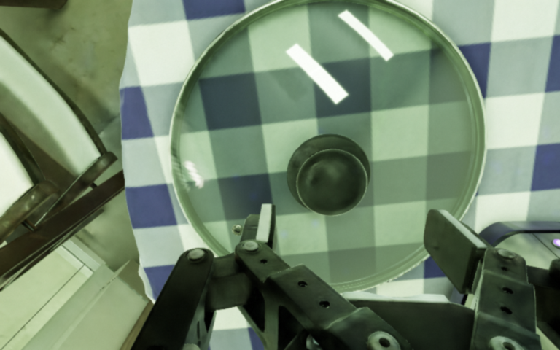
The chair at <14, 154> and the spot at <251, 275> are 19 in apart.
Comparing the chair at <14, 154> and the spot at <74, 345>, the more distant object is the spot at <74, 345>.
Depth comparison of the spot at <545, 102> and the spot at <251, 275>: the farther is the spot at <545, 102>.
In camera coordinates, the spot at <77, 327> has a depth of 34 in.
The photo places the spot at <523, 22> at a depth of 9 in.
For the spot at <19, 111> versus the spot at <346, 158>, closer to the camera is the spot at <346, 158>.
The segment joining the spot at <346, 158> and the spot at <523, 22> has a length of 6 in.
